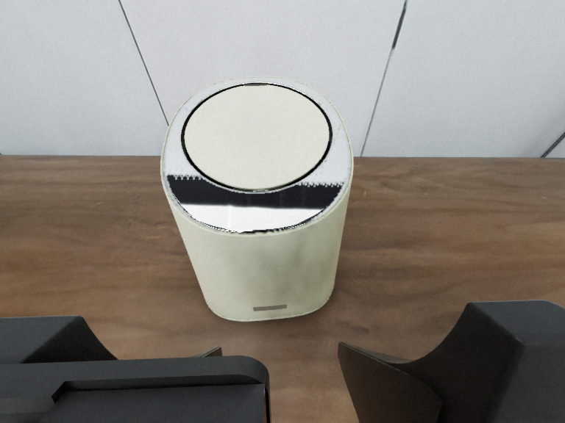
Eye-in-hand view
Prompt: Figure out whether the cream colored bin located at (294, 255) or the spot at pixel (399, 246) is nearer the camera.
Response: cream colored bin located at (294, 255)

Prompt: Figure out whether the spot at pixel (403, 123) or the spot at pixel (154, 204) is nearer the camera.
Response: spot at pixel (154, 204)

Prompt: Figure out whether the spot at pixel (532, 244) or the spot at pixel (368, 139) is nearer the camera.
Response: spot at pixel (532, 244)

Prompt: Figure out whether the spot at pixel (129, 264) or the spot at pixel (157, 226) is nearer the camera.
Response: spot at pixel (129, 264)

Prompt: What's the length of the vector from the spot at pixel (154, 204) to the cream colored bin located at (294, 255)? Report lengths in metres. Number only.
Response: 0.252

